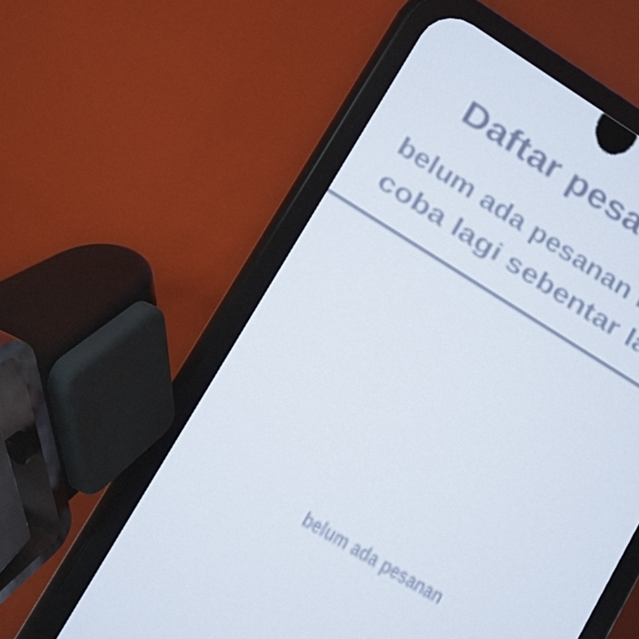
Operator: Let me know the depth of the spot at pixel <507, 256>.
Robot: 0.143 meters
Operator: Give the depth of the spot at pixel <610, 254> relative to the camera.
Robot: 0.145 meters
Operator: depth from camera for the spot at pixel <610, 295>
Robot: 0.145 meters
Operator: The spot at pixel <473, 506> farther than the spot at pixel <2, 385> by?
Robot: 0.033 meters
